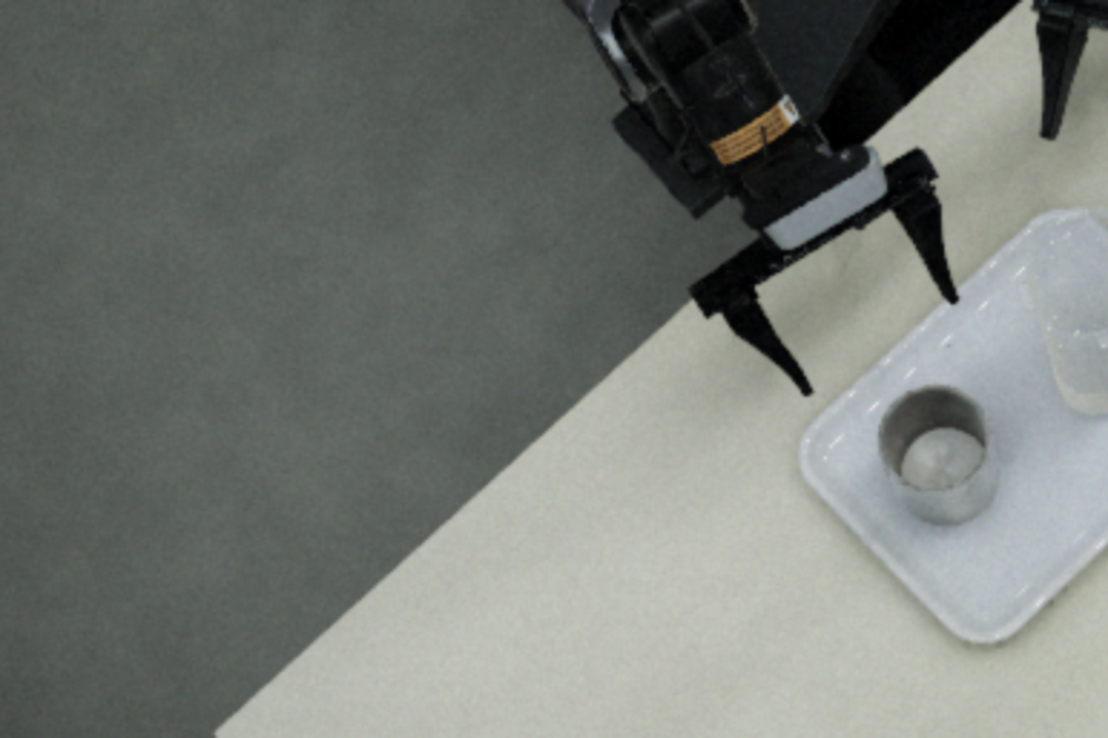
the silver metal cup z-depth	1.4 metres.
